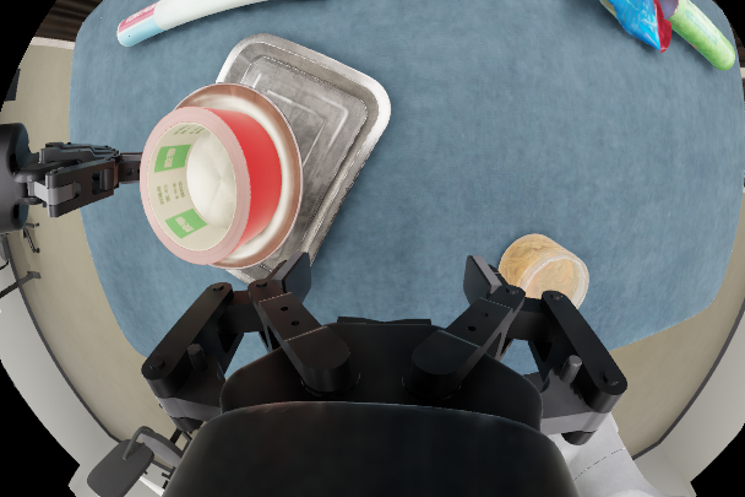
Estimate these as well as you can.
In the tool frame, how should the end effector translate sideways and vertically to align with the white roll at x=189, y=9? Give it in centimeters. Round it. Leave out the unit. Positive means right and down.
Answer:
[-22, -25]
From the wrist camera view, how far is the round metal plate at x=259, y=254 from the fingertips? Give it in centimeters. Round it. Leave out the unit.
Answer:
10
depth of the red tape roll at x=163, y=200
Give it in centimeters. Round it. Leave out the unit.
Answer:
16
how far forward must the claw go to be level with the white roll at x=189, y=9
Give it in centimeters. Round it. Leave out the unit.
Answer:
10
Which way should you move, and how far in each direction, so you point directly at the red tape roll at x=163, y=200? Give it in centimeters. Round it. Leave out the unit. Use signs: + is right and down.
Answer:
[-16, -4]
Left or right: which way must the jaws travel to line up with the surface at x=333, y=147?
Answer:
left
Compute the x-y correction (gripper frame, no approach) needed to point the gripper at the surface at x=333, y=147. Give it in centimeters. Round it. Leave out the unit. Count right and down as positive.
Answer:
[-6, -7]
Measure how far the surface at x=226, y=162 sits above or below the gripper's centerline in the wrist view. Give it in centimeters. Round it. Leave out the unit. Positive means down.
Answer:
-6
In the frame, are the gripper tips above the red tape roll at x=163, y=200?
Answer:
no
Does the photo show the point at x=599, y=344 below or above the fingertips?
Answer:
below
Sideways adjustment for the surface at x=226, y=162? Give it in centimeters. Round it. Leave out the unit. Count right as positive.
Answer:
-12
